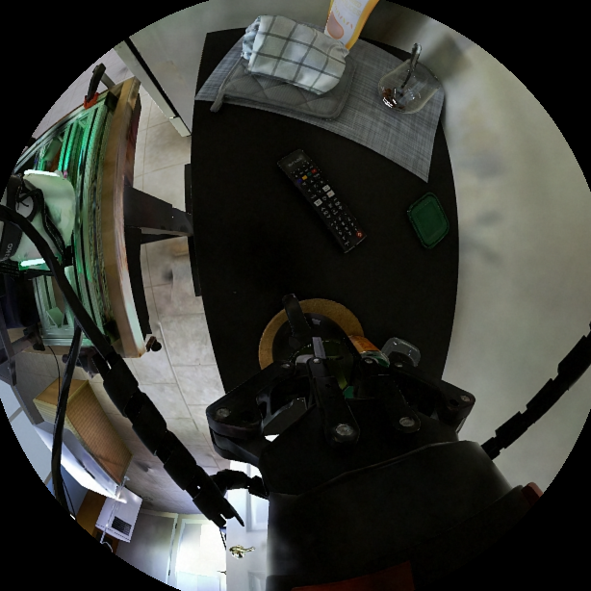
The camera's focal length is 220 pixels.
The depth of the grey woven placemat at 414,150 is 29.8 centimetres.
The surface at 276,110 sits 25.6 centimetres from the camera.
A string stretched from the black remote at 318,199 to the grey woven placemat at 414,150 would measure 23.8 centimetres.
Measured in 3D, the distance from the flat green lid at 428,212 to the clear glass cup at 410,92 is 22.1 centimetres.
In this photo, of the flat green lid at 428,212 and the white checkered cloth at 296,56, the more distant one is the flat green lid.
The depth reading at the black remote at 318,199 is 28.0 centimetres.
